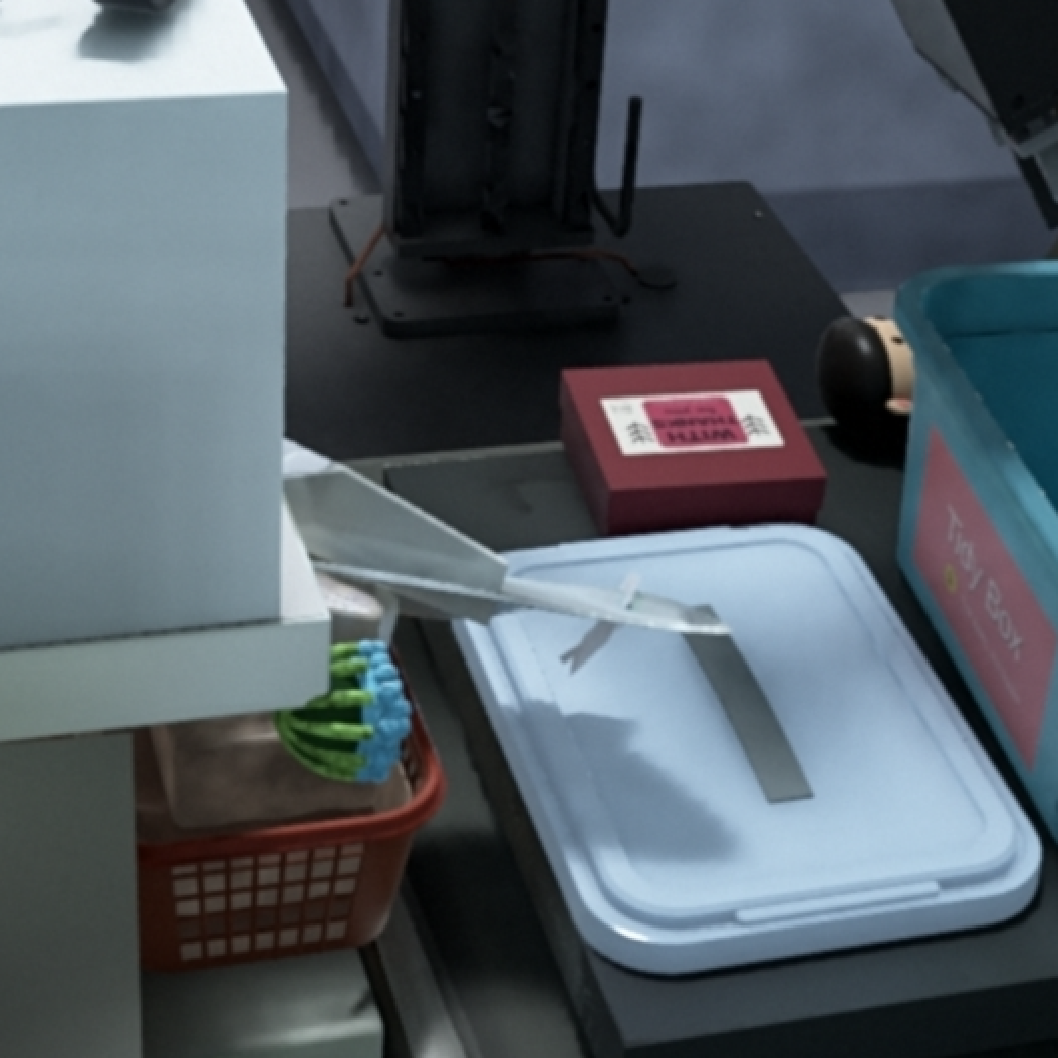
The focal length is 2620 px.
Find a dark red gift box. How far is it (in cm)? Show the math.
Position in the image: (693, 476)
Opposite edges: (568, 455), (810, 443)
Apparent size = sqrt((810 - 568)^2 + (455 - 443)^2) = 242 px
Actual size ≈ 12.0 cm
Distance from the camera = focal length * actual size / apparent size = 2620 * 12.0 / 242 = 129.9 cm
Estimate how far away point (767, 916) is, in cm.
101.8
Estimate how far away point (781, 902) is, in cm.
102.4
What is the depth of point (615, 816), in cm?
105.6
